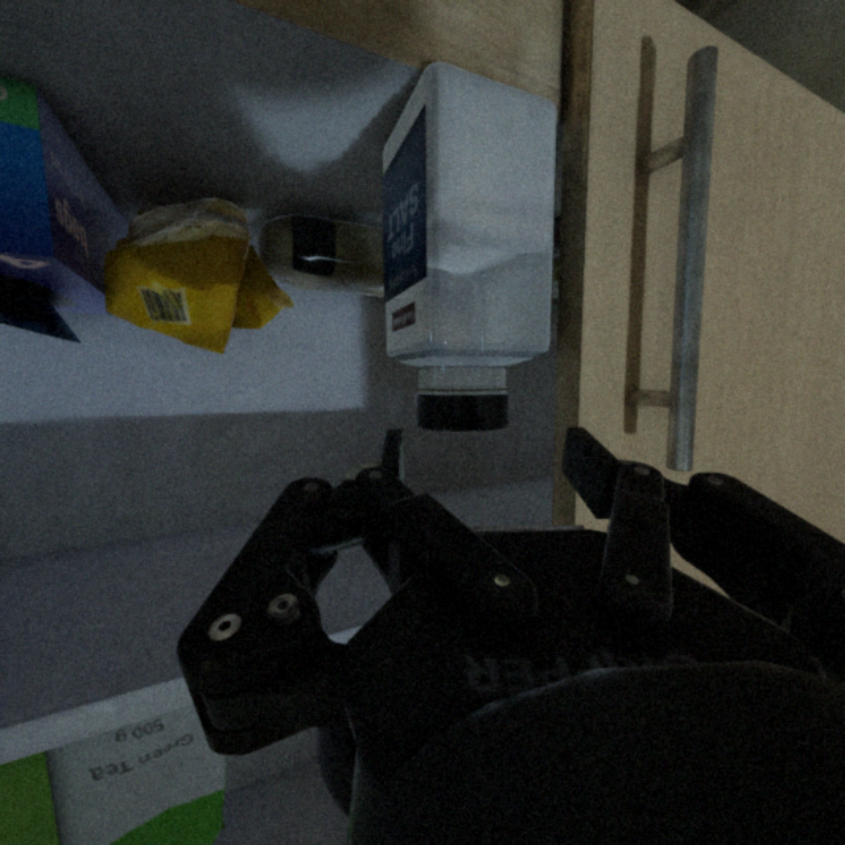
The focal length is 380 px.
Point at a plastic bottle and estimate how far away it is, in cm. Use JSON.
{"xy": [468, 325], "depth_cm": 17.9}
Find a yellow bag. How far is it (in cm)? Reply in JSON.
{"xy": [201, 264], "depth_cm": 23.0}
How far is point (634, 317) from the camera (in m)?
0.217
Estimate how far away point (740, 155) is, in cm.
24.4
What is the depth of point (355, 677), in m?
0.062
